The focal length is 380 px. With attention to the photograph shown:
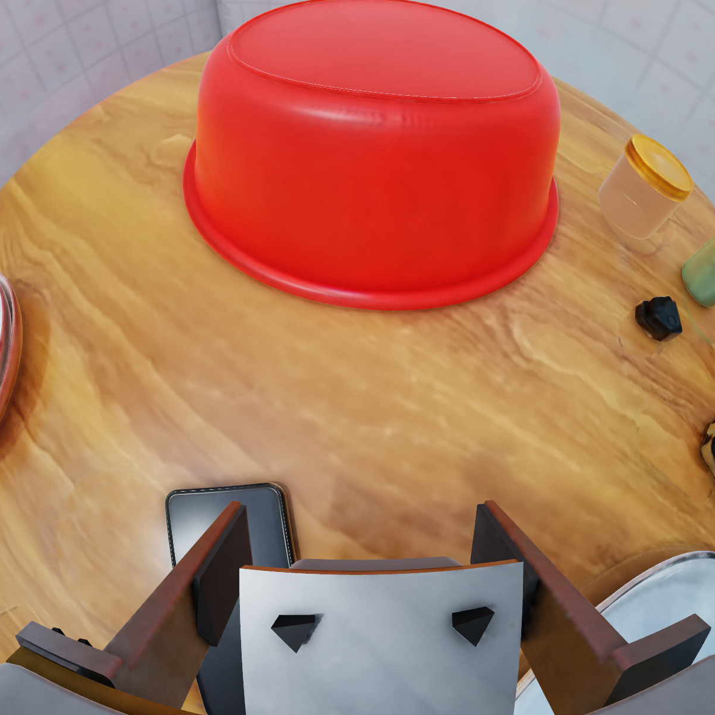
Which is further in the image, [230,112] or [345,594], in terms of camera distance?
[230,112]

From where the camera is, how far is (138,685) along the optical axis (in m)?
0.048

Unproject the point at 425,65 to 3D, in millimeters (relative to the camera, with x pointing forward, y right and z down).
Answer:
(208, 47, -202)

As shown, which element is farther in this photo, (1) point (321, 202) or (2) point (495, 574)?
(1) point (321, 202)

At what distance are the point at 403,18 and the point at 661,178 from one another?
0.932 feet

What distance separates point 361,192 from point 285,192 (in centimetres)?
5.1

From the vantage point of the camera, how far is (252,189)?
238 mm

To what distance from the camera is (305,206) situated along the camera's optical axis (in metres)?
0.232

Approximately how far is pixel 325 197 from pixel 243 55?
0.447ft

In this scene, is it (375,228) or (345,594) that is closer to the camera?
(345,594)

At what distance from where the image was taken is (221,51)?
8.55 inches

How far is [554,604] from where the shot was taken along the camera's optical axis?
73 mm

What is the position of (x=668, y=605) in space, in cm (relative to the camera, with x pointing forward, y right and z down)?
(18.8, 25.2, 20.2)

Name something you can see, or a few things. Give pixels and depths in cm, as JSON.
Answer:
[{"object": "red upturned basin", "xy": [357, 213], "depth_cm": 22.9}, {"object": "jar", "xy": [629, 210], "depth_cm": 30.7}]

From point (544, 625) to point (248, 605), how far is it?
0.089 m

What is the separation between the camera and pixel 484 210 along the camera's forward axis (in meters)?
0.237

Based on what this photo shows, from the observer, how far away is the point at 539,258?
0.308 m

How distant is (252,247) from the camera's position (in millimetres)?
281
